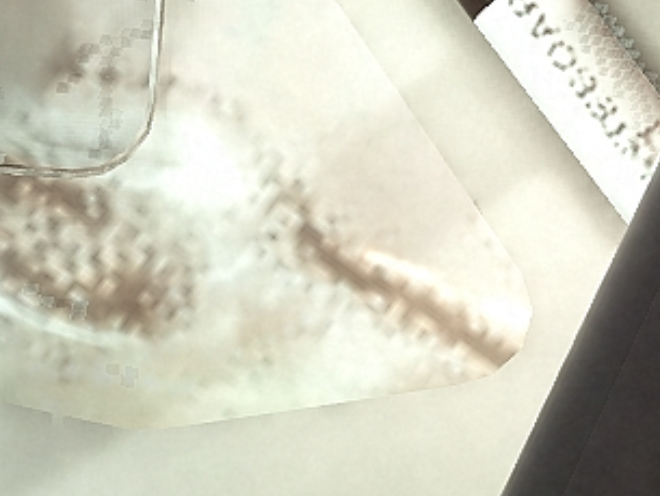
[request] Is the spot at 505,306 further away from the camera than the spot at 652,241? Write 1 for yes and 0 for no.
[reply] 1
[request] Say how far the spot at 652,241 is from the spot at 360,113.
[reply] Roughly 11.7 cm.
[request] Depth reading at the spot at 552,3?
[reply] Roughly 27.1 cm.
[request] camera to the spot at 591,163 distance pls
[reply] Roughly 27.5 cm.
